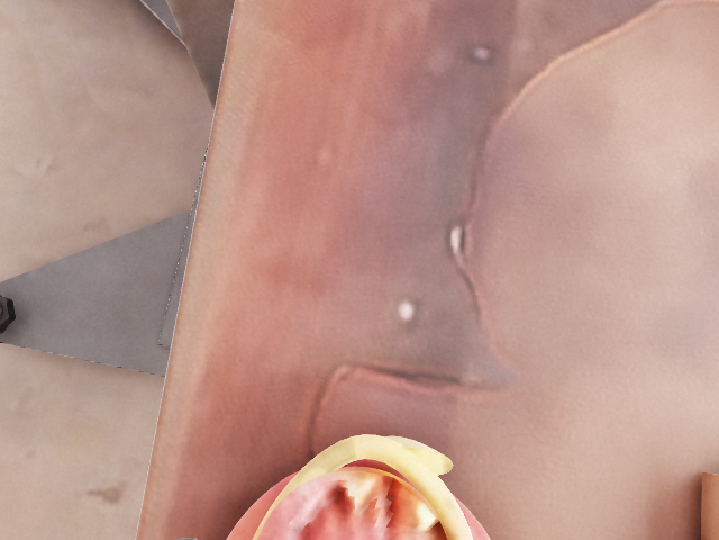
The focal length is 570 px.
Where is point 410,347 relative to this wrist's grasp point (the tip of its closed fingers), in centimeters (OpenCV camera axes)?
(1.5, -3.9, 6.5)

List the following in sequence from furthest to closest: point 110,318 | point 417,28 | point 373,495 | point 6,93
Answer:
1. point 6,93
2. point 110,318
3. point 417,28
4. point 373,495

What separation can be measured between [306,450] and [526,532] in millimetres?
67

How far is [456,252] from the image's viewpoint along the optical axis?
0.590 feet

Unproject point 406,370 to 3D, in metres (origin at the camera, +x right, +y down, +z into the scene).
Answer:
(0.014, 0.030, 0.172)

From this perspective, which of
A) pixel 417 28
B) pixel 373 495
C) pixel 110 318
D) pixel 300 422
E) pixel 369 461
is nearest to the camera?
pixel 373 495

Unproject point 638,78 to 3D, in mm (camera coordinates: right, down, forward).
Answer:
(95, -65, 195)

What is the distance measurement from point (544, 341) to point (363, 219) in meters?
0.07

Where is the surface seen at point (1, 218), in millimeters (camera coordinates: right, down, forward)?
(-618, -88, 993)

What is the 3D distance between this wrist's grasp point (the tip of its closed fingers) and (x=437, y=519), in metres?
0.02

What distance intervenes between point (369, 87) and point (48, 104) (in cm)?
104.8

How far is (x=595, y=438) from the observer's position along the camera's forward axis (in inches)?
6.66

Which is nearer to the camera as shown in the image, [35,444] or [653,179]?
[653,179]

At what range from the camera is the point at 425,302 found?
6.93 inches

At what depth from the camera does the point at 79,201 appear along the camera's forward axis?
1.00 metres

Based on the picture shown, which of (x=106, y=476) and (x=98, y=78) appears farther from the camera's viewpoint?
(x=98, y=78)

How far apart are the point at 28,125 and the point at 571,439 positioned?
1125 millimetres

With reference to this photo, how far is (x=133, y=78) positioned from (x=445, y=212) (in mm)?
1034

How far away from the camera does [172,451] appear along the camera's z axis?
165 millimetres

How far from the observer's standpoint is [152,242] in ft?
3.05

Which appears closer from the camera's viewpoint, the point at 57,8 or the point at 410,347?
the point at 410,347

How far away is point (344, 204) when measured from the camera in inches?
7.16

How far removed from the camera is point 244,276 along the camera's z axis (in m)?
0.18

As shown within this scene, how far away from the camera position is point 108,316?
0.90 metres

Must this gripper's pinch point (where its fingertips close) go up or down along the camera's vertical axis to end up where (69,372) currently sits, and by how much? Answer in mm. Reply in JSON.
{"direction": "down", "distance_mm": 106}

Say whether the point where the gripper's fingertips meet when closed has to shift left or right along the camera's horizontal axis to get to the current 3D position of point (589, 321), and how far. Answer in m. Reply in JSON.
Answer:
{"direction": "right", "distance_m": 0.071}

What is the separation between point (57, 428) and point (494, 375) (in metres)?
0.94
